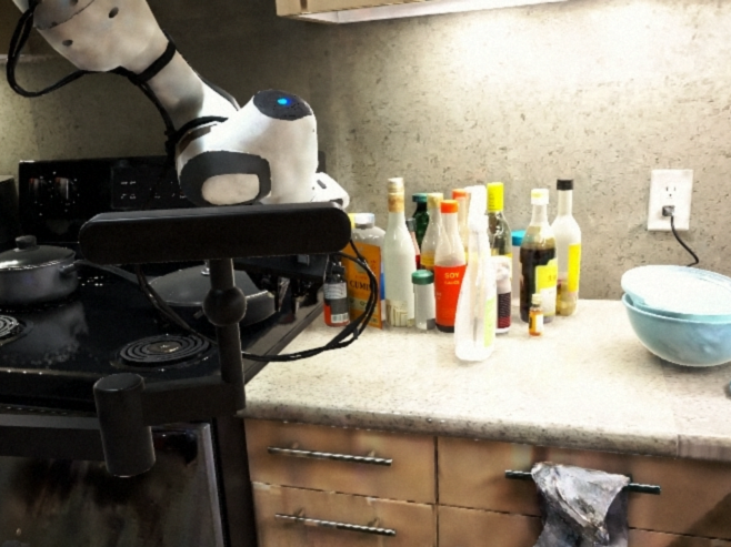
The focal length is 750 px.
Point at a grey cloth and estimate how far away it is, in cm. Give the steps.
Pixel: (578, 498)
Edge pixels: (541, 513), (627, 517)
Size in the image = √((627 − 541)² + (517 − 513)²) = 86 px
True size ≈ 11.6 cm
Depth = focal length × true size ÷ size in the image = 750 × 11.6 ÷ 86 = 101.2 cm
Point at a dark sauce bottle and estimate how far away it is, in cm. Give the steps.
Pixel: (542, 270)
Edge pixels: (518, 256), (557, 256)
Size in the image = 557 − 518 = 39 px
True size ≈ 7.0 cm
Depth = focal length × true size ÷ size in the image = 750 × 7.0 ÷ 39 = 134.6 cm
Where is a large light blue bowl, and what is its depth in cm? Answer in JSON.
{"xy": [672, 346], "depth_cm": 114.3}
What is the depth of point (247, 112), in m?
0.890
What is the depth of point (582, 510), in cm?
100.9
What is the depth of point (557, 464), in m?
1.051
